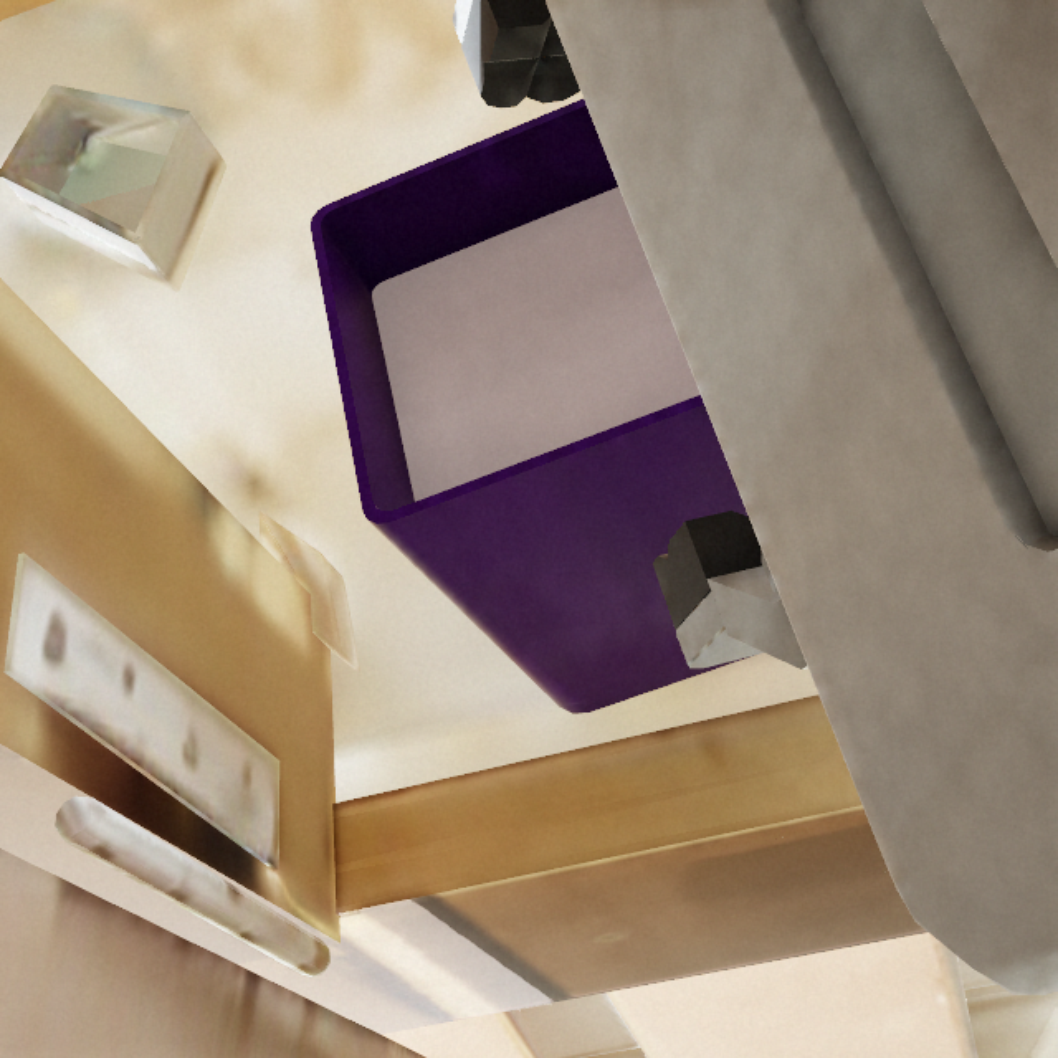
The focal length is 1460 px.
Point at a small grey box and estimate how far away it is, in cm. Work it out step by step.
Location: (167, 189)
Edge pixels: (82, 243), (155, 104)
Size in the image = sqrt((155 - 82)^2 + (243 - 104)^2) = 157 px
Real size ≈ 4.7 cm
Depth = focal length * real size / size in the image = 1460 * 4.7 / 157 = 43.7 cm
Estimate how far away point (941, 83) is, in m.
0.107
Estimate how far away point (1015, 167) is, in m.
0.097
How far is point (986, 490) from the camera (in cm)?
10.7
